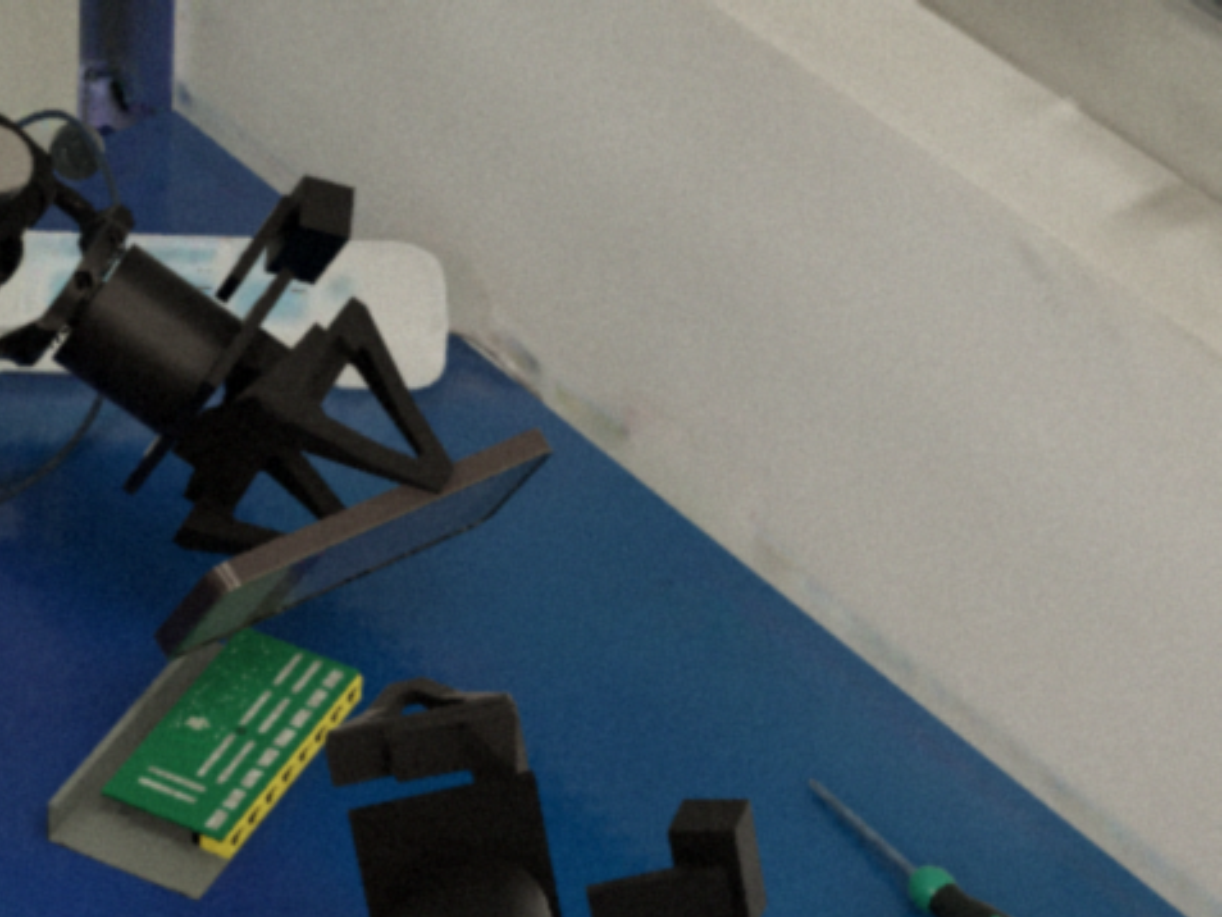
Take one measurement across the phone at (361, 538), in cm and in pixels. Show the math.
Real span ≈ 17.7 cm
Endpoints: (158, 628), (553, 454)
Apparent span = sqrt((553 - 158)^2 + (628 - 454)^2) = 432 px
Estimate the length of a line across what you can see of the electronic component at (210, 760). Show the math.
Real span ≈ 7.4 cm
Endpoints: (136, 700), (271, 810)
Apparent span = sqrt((271 - 136)^2 + (810 - 700)^2) = 174 px
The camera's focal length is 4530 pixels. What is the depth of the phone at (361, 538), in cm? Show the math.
Depth = focal length * real span / apparent span = 4530 * 17.7 / 432 = 185.6 cm
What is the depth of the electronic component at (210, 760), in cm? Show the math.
Depth = focal length * real span / apparent span = 4530 * 7.4 / 174 = 192.7 cm
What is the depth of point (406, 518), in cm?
178.8
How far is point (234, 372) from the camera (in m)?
1.819
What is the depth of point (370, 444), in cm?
177.0
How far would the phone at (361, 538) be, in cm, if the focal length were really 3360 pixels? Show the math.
Depth = focal length * real span / apparent span = 3360 * 17.7 / 432 = 137.7 cm
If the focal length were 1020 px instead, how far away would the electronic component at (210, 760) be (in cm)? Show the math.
Depth = focal length * real span / apparent span = 1020 * 7.4 / 174 = 43.4 cm
